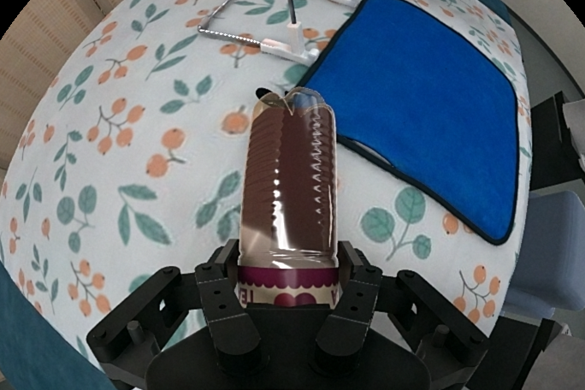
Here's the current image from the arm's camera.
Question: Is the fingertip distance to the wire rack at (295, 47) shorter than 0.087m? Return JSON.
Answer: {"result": false}

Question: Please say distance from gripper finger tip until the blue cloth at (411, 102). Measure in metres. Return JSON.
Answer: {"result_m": 0.204}

